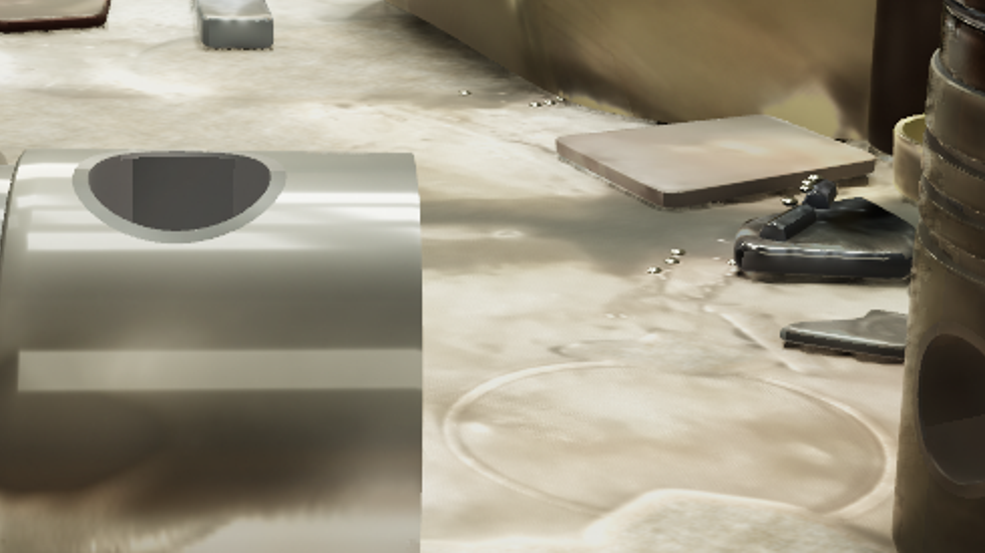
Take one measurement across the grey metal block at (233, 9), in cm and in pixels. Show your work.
True size ≈ 3.3 cm
Edge pixels: (194, 9), (269, 9)
Apparent size = 269 - 194 = 75 px
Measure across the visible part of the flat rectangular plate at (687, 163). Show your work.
True size ≈ 10.1 cm
Edge pixels: (595, 174), (849, 146)
Apparent size = sqrt((849 - 595)^2 + (174 - 146)^2) = 256 px
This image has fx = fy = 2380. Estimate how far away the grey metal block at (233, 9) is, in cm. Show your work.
Distance = focal length * true size / apparent size = 2380 * 3.3 / 75 = 104.7 cm
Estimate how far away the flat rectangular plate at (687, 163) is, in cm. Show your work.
Distance = focal length * true size / apparent size = 2380 * 10.1 / 256 = 93.9 cm
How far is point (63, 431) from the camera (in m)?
0.441
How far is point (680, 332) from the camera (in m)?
0.724
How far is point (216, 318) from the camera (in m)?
0.451
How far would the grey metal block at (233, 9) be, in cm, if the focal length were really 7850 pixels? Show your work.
Distance = focal length * true size / apparent size = 7850 * 3.3 / 75 = 345.4 cm
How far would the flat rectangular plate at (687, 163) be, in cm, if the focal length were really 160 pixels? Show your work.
Distance = focal length * true size / apparent size = 160 * 10.1 / 256 = 6.3 cm
